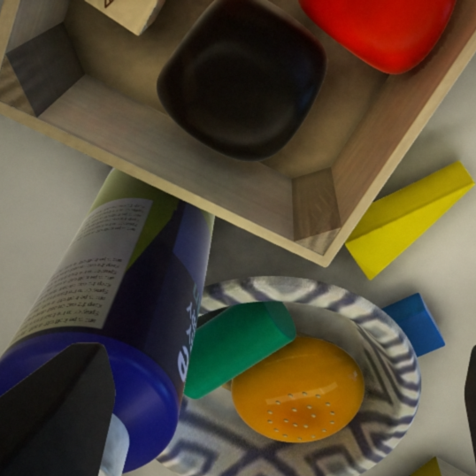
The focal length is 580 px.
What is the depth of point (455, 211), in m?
0.282
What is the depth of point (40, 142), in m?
0.254
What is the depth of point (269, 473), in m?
0.331
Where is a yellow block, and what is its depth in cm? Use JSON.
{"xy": [405, 218], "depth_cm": 25.0}
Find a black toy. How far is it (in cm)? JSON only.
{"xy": [240, 99], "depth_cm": 19.5}
